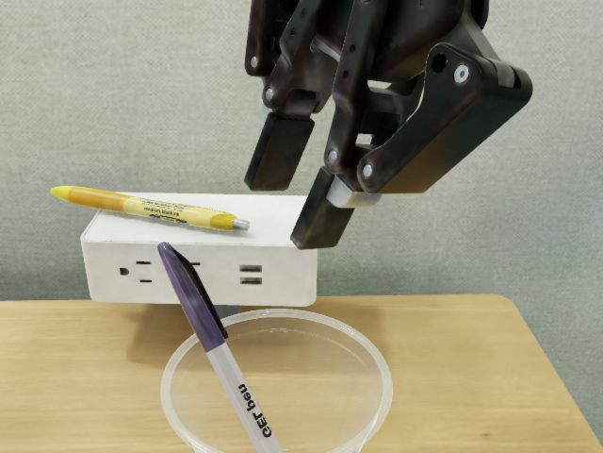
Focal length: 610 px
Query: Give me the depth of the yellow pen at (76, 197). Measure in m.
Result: The camera is 0.38 m from the yellow pen at (76, 197).
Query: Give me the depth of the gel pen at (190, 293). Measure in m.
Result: The camera is 0.28 m from the gel pen at (190, 293).
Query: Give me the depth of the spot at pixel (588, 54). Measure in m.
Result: The camera is 0.48 m from the spot at pixel (588, 54).
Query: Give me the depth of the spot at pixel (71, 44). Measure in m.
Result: The camera is 0.45 m from the spot at pixel (71, 44).
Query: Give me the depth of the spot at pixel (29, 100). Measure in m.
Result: The camera is 0.47 m from the spot at pixel (29, 100).
